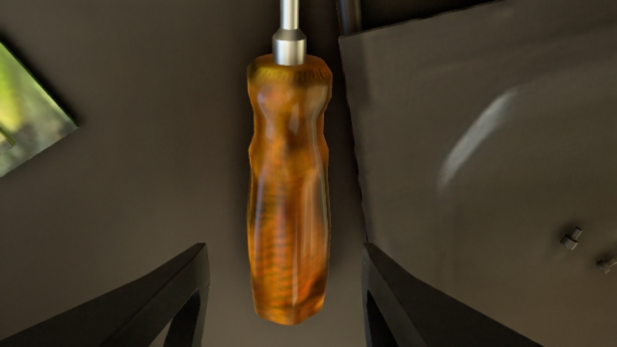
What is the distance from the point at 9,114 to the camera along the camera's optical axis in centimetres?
16.9

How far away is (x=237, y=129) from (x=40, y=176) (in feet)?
0.238

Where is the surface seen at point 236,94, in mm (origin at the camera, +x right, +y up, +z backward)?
(-26, 28, -186)

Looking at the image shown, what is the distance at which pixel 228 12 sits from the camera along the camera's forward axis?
0.565ft

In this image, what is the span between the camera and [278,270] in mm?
190

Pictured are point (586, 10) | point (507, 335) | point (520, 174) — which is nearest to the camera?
point (507, 335)

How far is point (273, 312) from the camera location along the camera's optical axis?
201 mm

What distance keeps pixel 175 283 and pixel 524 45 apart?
147 mm

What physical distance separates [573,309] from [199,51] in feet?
0.730

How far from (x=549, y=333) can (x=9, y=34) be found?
0.275 m

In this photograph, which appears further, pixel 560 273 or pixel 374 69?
pixel 560 273

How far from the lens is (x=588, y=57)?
0.194 meters

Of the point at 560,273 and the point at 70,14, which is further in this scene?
the point at 560,273

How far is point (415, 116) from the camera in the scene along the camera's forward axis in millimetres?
193

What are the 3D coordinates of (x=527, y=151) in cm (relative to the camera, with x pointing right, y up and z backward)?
(8.9, 0.9, -20.9)

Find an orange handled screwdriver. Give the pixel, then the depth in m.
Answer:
[305,90], 0.159 m

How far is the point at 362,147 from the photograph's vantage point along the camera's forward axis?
0.639ft

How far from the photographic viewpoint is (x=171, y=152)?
0.628 ft
